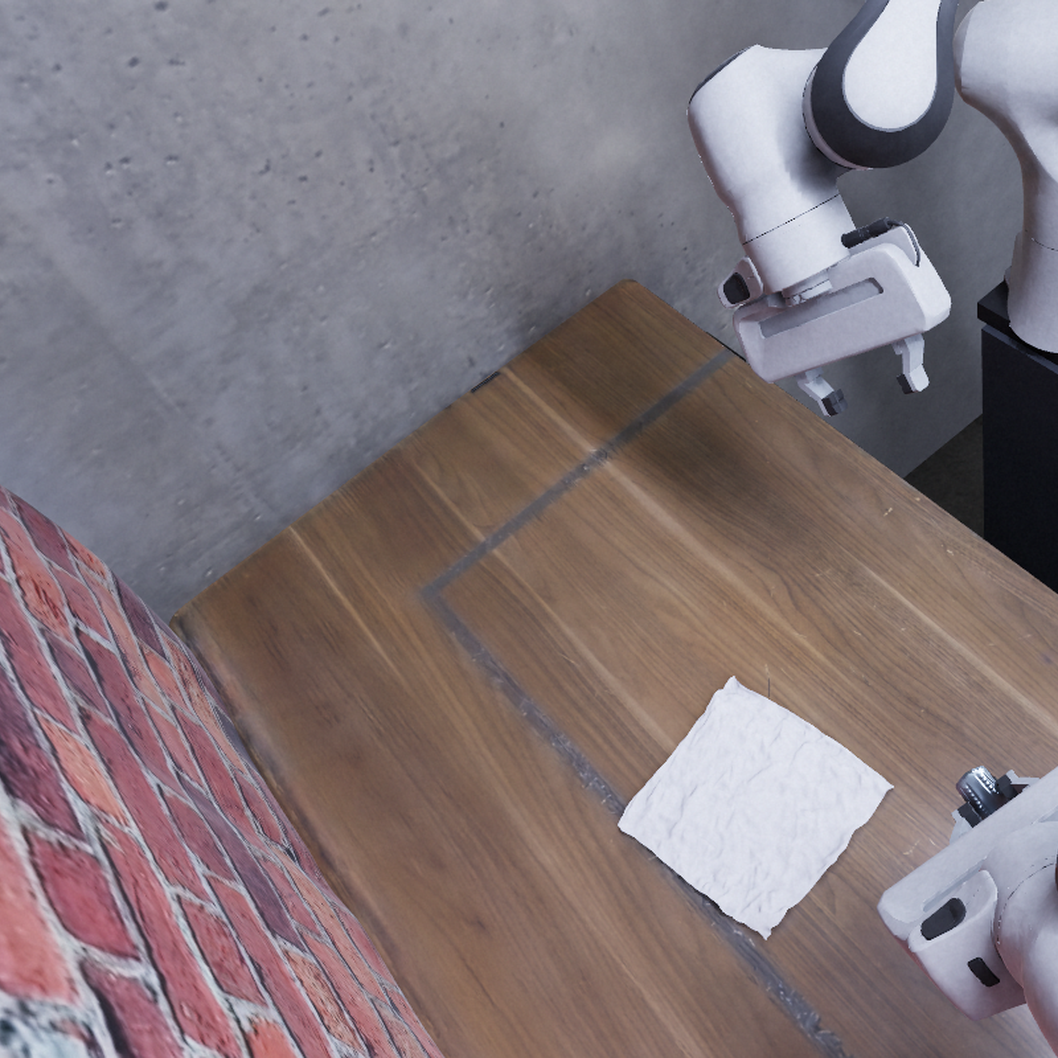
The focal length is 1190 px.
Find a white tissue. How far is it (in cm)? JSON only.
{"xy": [724, 802], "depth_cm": 116.3}
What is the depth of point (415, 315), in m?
1.451
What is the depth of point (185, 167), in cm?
118.4
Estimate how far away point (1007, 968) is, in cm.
68.7
